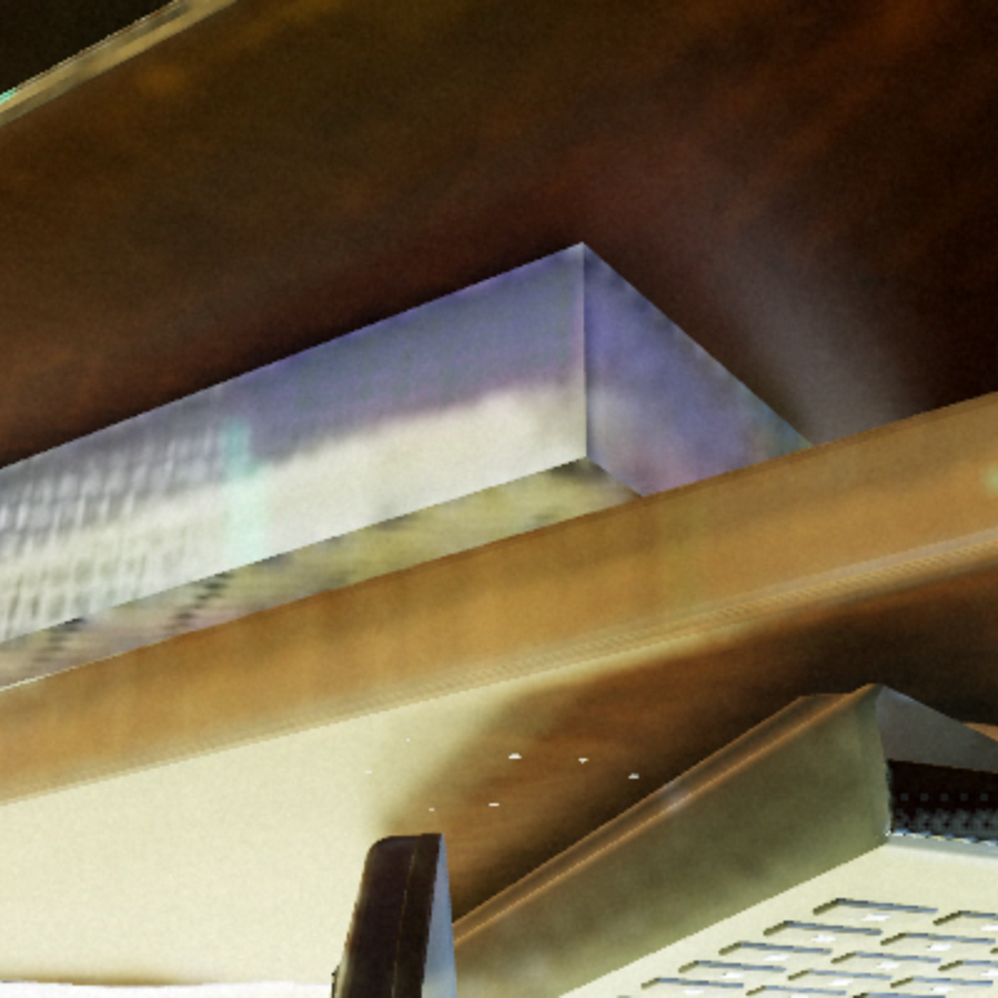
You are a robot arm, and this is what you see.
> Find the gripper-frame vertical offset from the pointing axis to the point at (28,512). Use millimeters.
down: 17mm
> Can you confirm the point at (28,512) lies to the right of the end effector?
no
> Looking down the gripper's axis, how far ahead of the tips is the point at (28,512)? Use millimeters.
204mm
